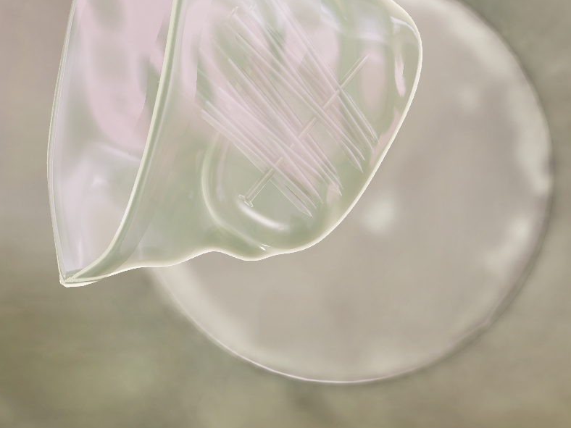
Pick the nearer of the point at (297, 261) and the point at (97, 333).
Options: the point at (97, 333) | the point at (297, 261)
the point at (97, 333)
depth of the point at (391, 345)
Options: 22.2 centimetres | 13.6 centimetres | 36.3 centimetres
22.2 centimetres
If I'm looking through this camera, how far away is the point at (481, 308)?
Options: 10.5 centimetres | 47.5 centimetres | 22.3 centimetres
22.3 centimetres
The point at (124, 316) or the point at (1, 251), which one's closer?
Options: the point at (124, 316) | the point at (1, 251)
the point at (1, 251)
